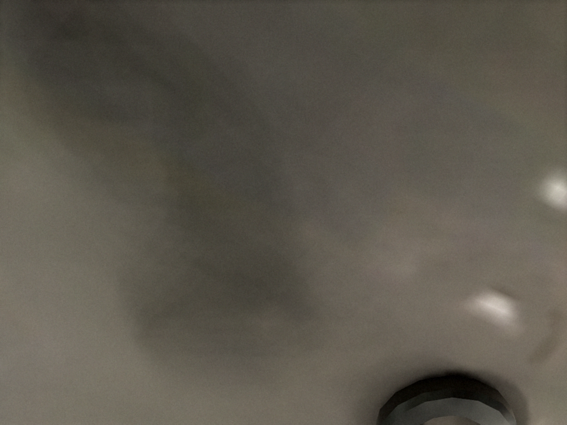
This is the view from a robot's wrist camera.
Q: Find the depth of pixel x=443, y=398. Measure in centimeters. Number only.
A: 10.5
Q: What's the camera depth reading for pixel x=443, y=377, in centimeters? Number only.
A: 10.8
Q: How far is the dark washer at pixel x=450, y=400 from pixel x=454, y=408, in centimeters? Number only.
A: 0.2
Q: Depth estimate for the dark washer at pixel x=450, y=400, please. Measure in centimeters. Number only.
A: 10.5
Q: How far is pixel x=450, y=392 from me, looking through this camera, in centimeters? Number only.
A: 10.5
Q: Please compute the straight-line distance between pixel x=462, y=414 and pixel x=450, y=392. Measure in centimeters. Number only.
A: 0.5
